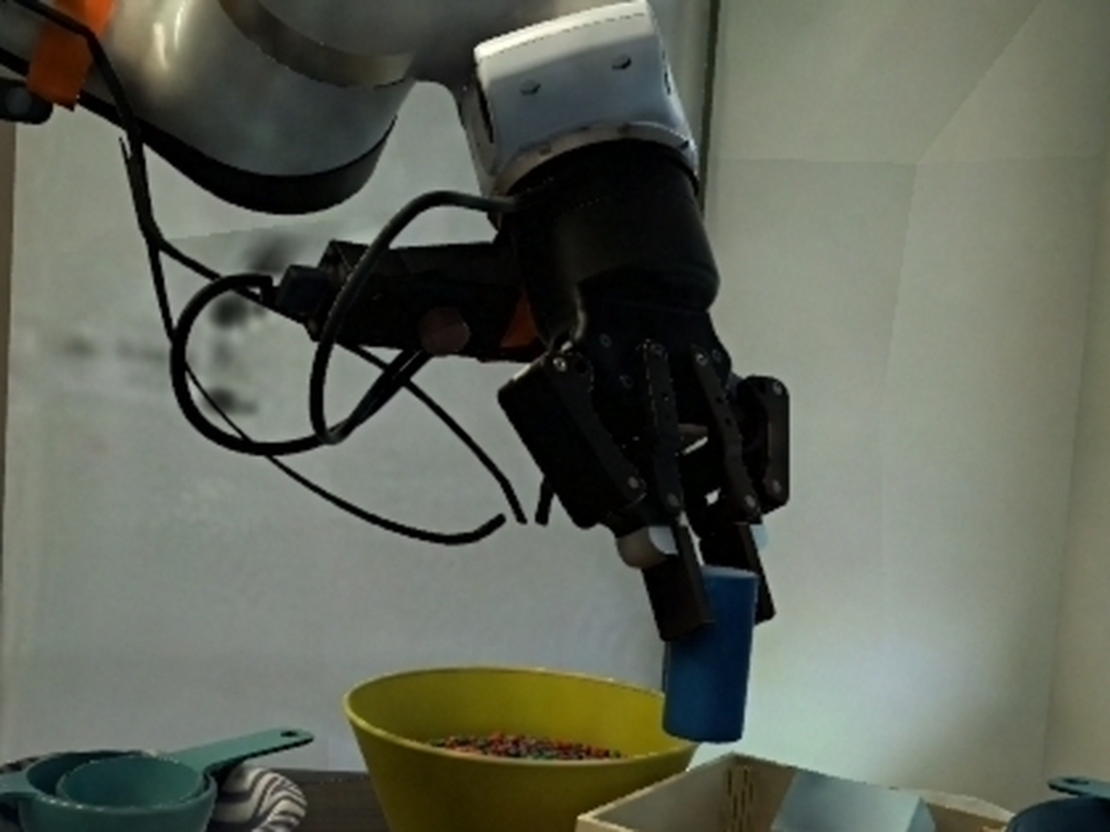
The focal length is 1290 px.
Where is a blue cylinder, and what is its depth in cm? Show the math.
Location: (695, 684)
Opposite edges: (701, 741), (718, 567)
Span in pixels = √((718 − 701)² + (741 − 567)²) = 175 px
True span ≈ 6.1 cm
Distance from the camera = focal length × true span ÷ span in pixels = 1290 × 6.1 ÷ 175 = 45.0 cm
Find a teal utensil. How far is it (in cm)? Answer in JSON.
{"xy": [128, 782], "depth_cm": 58.3}
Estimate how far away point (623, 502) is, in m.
0.439
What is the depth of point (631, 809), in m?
0.518
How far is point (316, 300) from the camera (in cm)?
50.5
